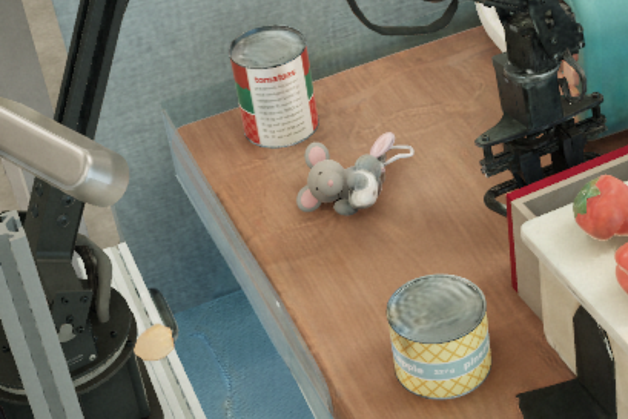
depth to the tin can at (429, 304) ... 101.2 cm
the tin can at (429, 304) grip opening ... 6.3 cm
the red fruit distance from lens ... 94.1 cm
